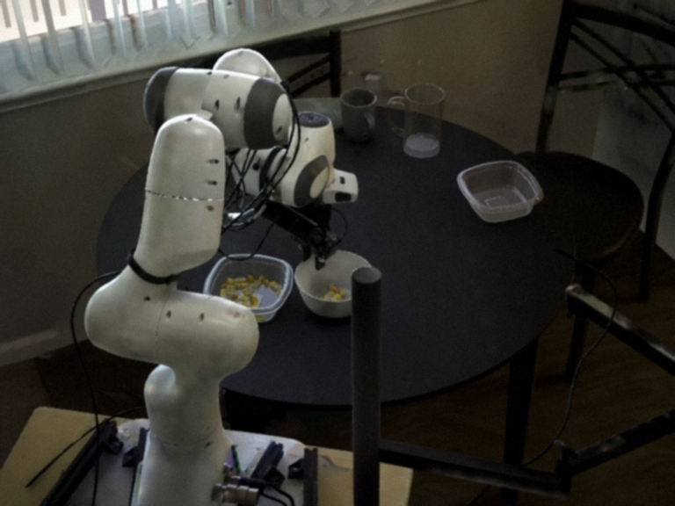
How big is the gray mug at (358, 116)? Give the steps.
Physical size ~ 13.3 cm
Edges: (358, 87), (358, 141)
Size in the image = 141 - 87 = 54 px
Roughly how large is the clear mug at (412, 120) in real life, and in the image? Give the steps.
Physical size ~ 17.3 cm
Edges: (410, 155), (416, 84)
Size in the image = sqrt((416 - 410)**2 + (155 - 84)**2) = 71 px
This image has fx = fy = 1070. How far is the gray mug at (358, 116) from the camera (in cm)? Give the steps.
Depth = focal length * physical size / size in the image = 1070 * 13.3 / 54 = 263.5 cm
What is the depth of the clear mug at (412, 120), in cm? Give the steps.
Depth = focal length * physical size / size in the image = 1070 * 17.3 / 71 = 260.7 cm
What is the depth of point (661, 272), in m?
3.41
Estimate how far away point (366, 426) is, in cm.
128.2
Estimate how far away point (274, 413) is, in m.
2.97
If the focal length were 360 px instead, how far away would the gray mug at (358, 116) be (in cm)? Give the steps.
Depth = focal length * physical size / size in the image = 360 * 13.3 / 54 = 88.7 cm
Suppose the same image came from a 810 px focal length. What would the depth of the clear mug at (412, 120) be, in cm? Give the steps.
Depth = focal length * physical size / size in the image = 810 * 17.3 / 71 = 197.4 cm
